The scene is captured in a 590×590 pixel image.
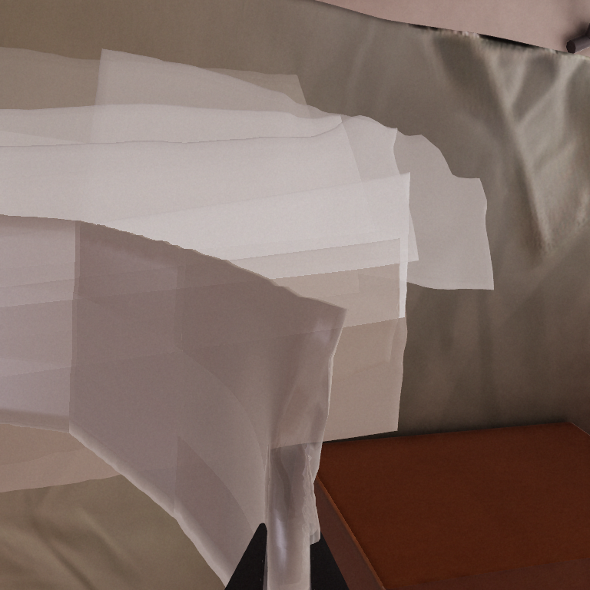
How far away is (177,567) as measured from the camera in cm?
39.2

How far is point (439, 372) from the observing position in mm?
406

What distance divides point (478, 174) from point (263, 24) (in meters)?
0.16

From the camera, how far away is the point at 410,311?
1.270ft

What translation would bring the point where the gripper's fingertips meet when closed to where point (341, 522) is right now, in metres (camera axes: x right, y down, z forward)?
(0.026, 0.071, 0.188)

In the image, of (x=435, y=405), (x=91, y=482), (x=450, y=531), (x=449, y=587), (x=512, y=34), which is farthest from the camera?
(x=512, y=34)

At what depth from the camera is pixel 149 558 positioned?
0.38 meters

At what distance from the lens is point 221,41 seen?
0.31 meters

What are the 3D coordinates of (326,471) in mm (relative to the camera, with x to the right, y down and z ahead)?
(19, 105, 355)

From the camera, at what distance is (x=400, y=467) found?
0.36 m

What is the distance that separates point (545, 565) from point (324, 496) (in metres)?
0.12

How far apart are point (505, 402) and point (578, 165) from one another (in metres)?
0.17

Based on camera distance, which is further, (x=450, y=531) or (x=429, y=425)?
(x=429, y=425)

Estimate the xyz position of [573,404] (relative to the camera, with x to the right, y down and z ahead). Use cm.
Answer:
(20.9, 8.2, 44.6)

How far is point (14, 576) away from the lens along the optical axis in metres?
0.36

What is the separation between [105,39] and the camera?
0.30 m

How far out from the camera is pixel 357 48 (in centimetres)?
33.5

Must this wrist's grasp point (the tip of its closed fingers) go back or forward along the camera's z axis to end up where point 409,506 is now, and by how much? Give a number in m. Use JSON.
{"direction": "forward", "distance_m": 0.200}

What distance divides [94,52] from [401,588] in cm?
29.5

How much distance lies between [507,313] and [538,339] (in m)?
0.04

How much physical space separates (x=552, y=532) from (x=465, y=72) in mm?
264

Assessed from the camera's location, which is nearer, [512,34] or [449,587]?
[449,587]

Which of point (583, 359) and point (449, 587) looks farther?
point (583, 359)

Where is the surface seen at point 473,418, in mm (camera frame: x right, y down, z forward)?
(127, 88, 424)

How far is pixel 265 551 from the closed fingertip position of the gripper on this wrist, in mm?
16

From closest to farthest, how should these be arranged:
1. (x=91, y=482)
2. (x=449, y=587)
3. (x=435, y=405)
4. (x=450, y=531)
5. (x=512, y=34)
(x=449, y=587), (x=450, y=531), (x=91, y=482), (x=435, y=405), (x=512, y=34)

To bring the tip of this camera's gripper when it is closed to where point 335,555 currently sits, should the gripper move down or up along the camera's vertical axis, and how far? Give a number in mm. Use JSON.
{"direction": "down", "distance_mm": 92}
